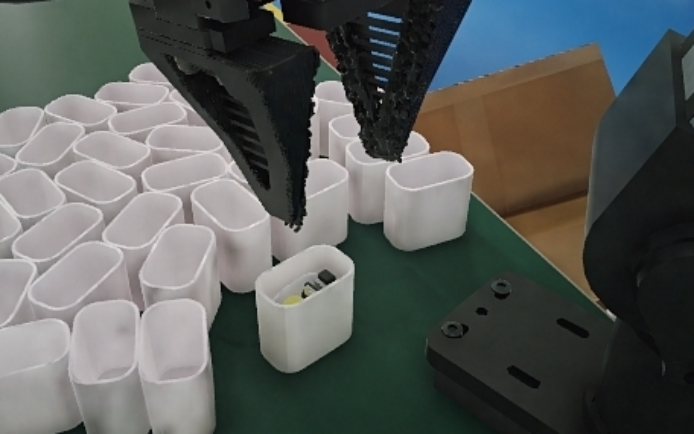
Query: Is the camera closer to the white charger housing near (309, 332) than to the empty white housing near (434, 209)?
Result: Yes.
Query: The point at (466, 338) — depth, in cm? Answer in a sentence.
Result: The distance from the camera to the point at (466, 338) is 34.7 cm.
Query: I'd like to know the distance between the white charger housing near (309, 332) and the empty white housing near (434, 209). Report lengths in cm. Answer in a sentence.
Result: The direct distance between the white charger housing near (309, 332) and the empty white housing near (434, 209) works out to 11.1 cm.
